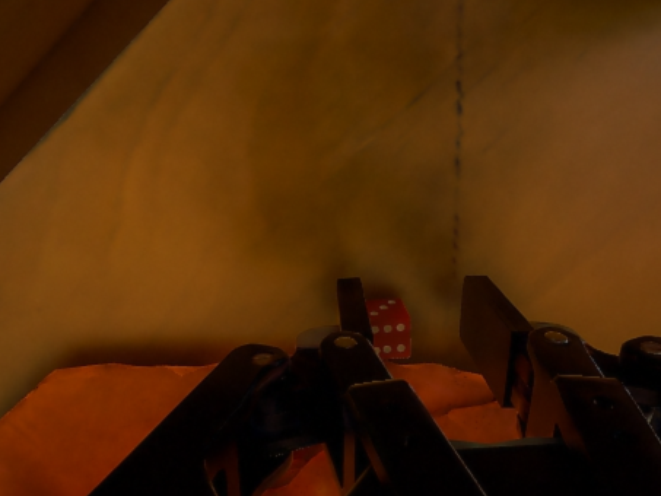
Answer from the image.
How far away does the surface at (275, 447) sit from the point where this was shot?
A) 4.6 in
B) 2.2 in
C) 1.1 in
D) 9.7 in
A) 4.6 in
How far off is the surface at (229, 434) from whoever took this picture?
A) 3.9 in
B) 2.1 in
C) 7.3 in
D) 13.7 in
A) 3.9 in
camera to the surface at (596, 398) distance pls
A) 3.8 in
B) 7.2 in
A) 3.8 in
Find the depth of the surface at (496, 347).
A) 2.7 in
B) 1.3 in
C) 0.6 in
D) 5.6 in
D) 5.6 in
Judging from the image, how far is the surface at (607, 476) from the surface at (275, 447)?
A) 5.6 in
B) 12.2 in
C) 26.8 in
D) 2.5 in
D) 2.5 in
Of the surface at (441, 371) and the surface at (607, 476), which sits deeper in the scene?
A) the surface at (441, 371)
B) the surface at (607, 476)
A) the surface at (441, 371)
Looking at this photo, what's the depth of the surface at (584, 461)?
A) 6.2 in
B) 3.4 in
B) 3.4 in
How far is the surface at (496, 347) from the surface at (584, 461)?
A) 4.2 in
B) 2.2 in
B) 2.2 in
